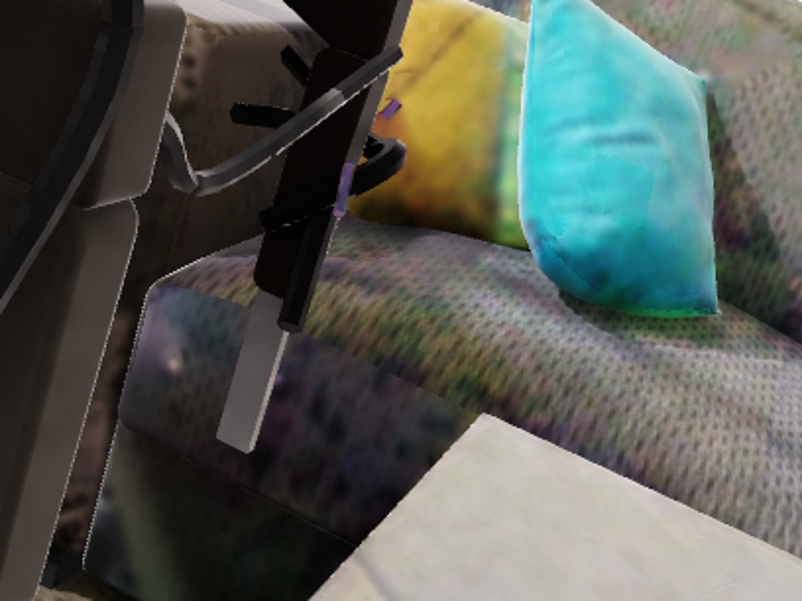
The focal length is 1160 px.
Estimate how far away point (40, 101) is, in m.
0.196
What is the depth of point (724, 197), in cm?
128.1
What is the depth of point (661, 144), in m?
1.087
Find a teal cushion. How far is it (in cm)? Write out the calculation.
Position in the image: (604, 222)
Edge pixels: (608, 15), (621, 312)
Apparent size = √((621 - 608)² + (312 - 15)²) = 297 px
Physical size ≈ 28.5 cm
Depth = focal length × physical size / apparent size = 1160 × 28.5 / 297 = 111.3 cm
